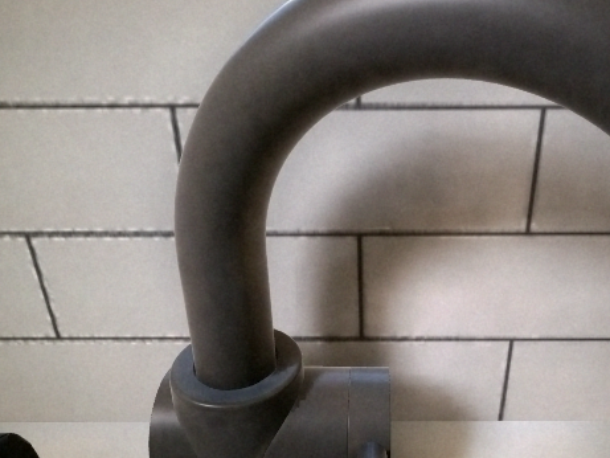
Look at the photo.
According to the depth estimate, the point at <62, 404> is 19.6 cm from the camera.
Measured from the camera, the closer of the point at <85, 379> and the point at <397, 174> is the point at <397, 174>.
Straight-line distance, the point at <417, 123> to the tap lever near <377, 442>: 8.3 cm.
